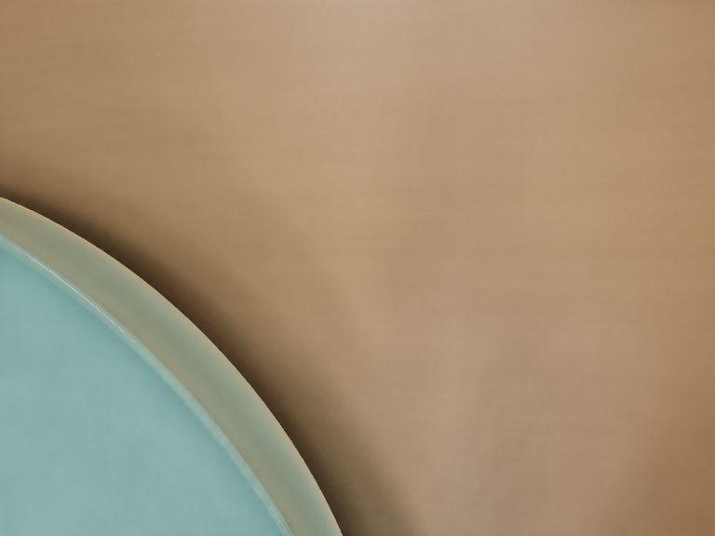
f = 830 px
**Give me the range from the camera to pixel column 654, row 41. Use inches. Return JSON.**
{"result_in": 3.8}

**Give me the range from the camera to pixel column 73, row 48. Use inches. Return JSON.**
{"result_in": 5.1}

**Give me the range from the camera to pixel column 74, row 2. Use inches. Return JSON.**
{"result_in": 5.0}

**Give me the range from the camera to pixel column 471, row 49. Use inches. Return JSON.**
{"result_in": 4.2}

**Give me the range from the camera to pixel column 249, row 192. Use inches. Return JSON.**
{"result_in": 5.0}

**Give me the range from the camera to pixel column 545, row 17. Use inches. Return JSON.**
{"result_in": 4.0}

